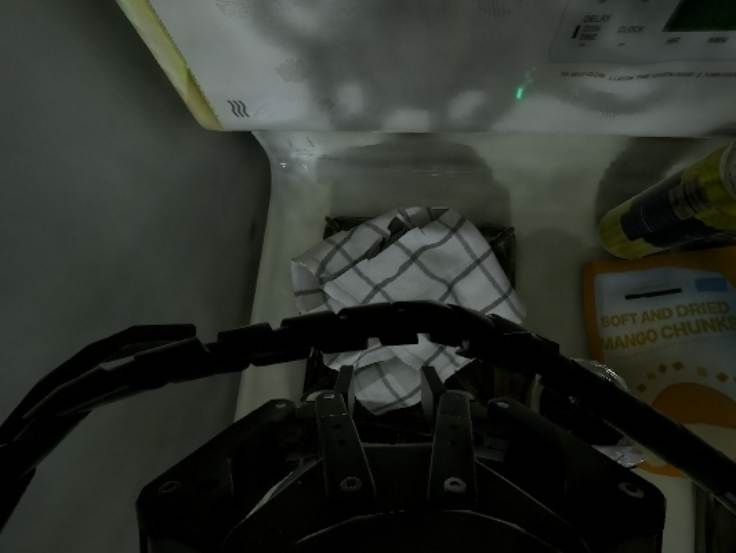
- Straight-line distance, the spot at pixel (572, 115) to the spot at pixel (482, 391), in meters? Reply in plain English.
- Taking depth into account, the spot at pixel (572, 115) and the spot at pixel (482, 391) are 0.27 meters apart.
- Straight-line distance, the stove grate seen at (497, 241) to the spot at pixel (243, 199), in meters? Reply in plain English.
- Taking depth into account, the stove grate seen at (497, 241) and the spot at pixel (243, 199) are 0.30 meters apart.
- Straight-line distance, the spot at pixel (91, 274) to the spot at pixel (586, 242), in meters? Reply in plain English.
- Taking depth into account, the spot at pixel (91, 274) and the spot at pixel (586, 242) are 0.45 meters apart.
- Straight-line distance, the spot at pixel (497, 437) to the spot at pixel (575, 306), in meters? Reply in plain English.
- Taking depth into account, the spot at pixel (497, 437) and the spot at pixel (575, 306) are 0.27 meters apart.
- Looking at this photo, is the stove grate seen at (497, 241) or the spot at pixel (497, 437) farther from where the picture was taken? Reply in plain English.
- Of the stove grate seen at (497, 241) and the spot at pixel (497, 437), the more remote from the camera is the stove grate seen at (497, 241).
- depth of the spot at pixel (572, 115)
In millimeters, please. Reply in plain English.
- From where the picture was taken, the spot at pixel (572, 115) is about 216 millimeters away.
